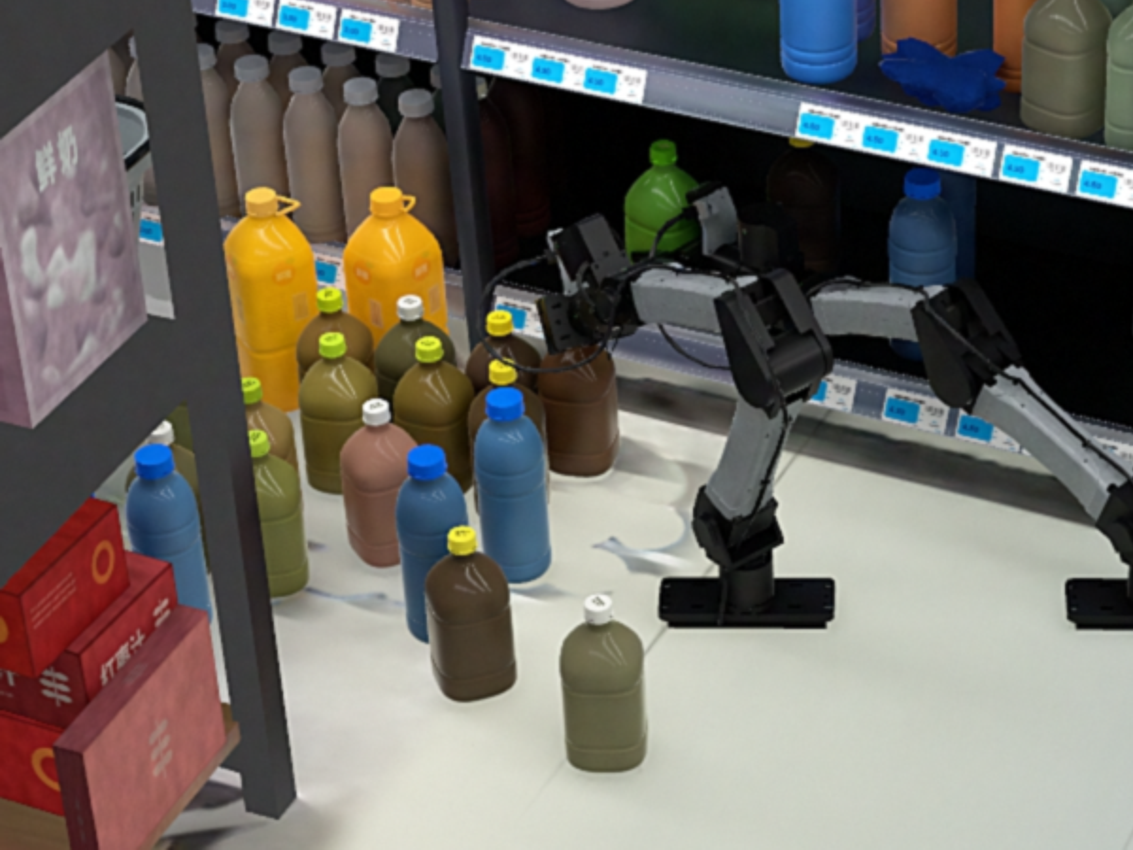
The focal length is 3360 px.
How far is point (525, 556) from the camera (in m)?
3.856
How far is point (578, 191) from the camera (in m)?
4.417
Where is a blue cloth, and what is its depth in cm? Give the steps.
Pixel: (939, 76)
Endpoints: (880, 67), (1006, 86)
Size in pixels = sqrt((1006 - 880)^2 + (86 - 67)^2) = 127 px
True size ≈ 14.4 cm
Depth = focal length * true size / size in pixels = 3360 * 14.4 / 127 = 381.0 cm
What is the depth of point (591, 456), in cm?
403.1
